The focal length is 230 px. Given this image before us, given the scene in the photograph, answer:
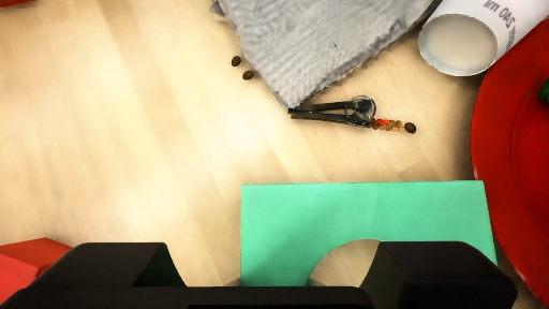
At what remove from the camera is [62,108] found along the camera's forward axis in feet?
0.617

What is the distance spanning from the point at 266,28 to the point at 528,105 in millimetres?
222

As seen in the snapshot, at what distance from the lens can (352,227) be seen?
135mm

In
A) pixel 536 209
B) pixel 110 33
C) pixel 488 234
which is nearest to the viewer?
pixel 488 234

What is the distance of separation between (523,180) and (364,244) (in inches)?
5.28

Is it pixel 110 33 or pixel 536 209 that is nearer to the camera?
pixel 536 209

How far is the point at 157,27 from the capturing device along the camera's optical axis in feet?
0.663

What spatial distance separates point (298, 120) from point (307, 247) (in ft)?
0.322

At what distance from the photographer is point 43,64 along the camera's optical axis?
19.5 centimetres

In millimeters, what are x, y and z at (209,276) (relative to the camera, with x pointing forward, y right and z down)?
(164, -47, 89)

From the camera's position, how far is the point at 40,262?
137mm

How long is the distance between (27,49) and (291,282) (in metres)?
0.289

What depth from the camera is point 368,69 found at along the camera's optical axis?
195 millimetres

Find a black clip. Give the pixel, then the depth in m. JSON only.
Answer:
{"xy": [358, 117], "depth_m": 0.179}

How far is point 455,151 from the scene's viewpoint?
181 millimetres

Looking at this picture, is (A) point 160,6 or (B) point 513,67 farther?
(A) point 160,6

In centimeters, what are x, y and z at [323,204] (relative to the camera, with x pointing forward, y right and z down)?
(13.7, 3.0, 3.0)

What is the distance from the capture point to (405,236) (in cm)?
13.4
